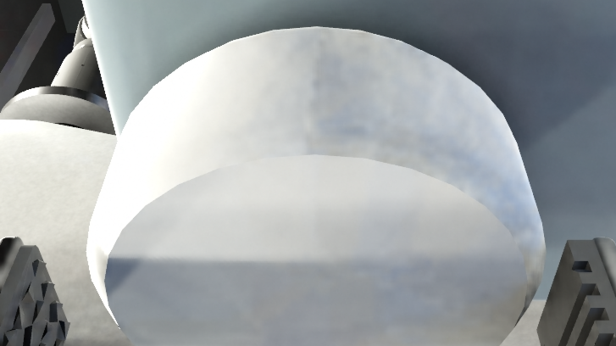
Input: Is 6 centimetres more than the distance from the fingertips to pixel x=470, y=124?
Output: yes
